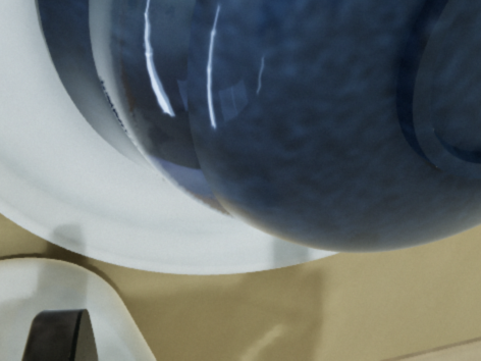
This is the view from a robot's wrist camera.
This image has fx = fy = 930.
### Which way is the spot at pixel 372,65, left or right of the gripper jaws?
right

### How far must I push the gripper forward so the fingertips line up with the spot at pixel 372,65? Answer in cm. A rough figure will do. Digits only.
5

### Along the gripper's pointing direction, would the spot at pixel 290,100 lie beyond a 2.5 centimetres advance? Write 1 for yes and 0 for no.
1

